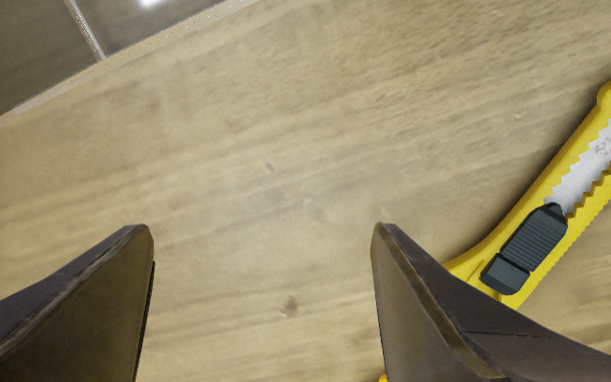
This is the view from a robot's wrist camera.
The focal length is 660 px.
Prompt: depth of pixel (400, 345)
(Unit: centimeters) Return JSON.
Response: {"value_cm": 12}

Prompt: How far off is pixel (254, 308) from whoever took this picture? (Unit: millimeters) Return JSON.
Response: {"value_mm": 281}

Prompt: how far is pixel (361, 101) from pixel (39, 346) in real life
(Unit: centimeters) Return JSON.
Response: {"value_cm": 17}

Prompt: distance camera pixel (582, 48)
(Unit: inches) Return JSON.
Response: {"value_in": 8}

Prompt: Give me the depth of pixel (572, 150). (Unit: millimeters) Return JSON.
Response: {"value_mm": 220}

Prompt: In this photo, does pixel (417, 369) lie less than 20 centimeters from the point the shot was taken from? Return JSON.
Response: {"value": true}

